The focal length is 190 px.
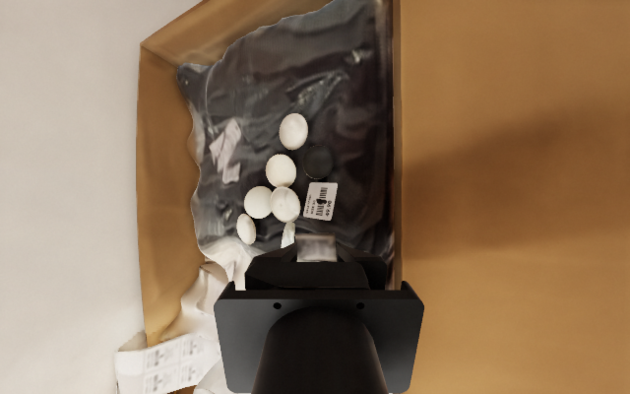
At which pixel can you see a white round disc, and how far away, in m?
(254, 206), 0.250 m

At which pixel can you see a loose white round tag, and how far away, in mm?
(278,166), 238 mm

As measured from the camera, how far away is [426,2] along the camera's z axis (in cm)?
13.5

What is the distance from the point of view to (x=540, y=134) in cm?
13.1

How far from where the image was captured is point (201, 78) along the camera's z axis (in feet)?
1.062

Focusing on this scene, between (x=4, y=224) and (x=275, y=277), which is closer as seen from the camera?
(x=275, y=277)

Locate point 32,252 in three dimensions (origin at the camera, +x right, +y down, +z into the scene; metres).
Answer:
(-0.351, 0.069, 0.232)

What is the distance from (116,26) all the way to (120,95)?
0.103 meters

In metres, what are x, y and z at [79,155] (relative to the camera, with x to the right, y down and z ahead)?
(-0.331, -0.059, 0.262)

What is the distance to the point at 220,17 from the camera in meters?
0.233

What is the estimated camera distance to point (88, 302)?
0.904 ft

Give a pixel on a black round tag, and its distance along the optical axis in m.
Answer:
[314,157], 0.218 m

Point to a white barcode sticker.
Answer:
[325, 188]

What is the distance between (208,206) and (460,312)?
36.9cm

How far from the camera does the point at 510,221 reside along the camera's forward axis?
0.134 meters

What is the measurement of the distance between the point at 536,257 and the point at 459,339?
81 mm

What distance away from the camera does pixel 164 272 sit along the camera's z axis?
0.340 meters

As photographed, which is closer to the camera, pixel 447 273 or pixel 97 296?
pixel 447 273

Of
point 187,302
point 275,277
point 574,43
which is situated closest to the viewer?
point 275,277

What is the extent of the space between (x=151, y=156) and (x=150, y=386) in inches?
14.73

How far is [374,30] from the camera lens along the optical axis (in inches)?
7.67
